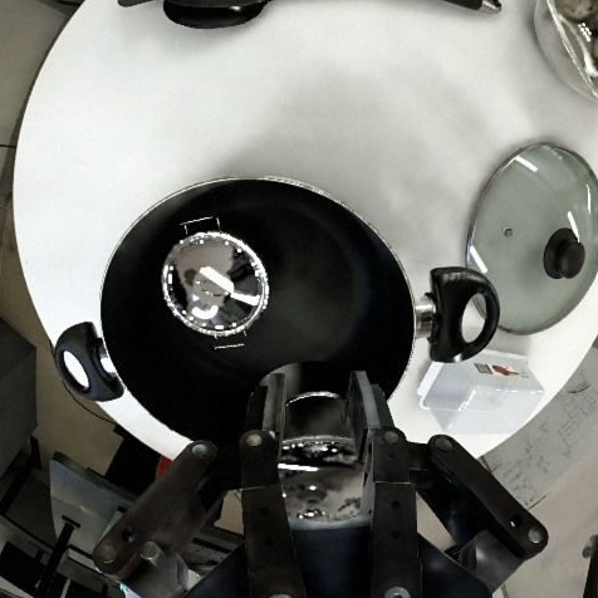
camera-to-glass pot lid @ [542, 185] distance: 9 inches
the shiny silver cookware @ [226, 290]-point [269, 504] closer to camera: Point [269, 504]
direct distance the shiny silver cookware @ [226, 290]–the glass pot lid @ [542, 185]: 13 inches
nearest pick (the white rectangular container @ [435, 367], point [407, 192]): Point [407, 192]
the white rectangular container @ [435, 367] / point [269, 504] distance: 12 inches
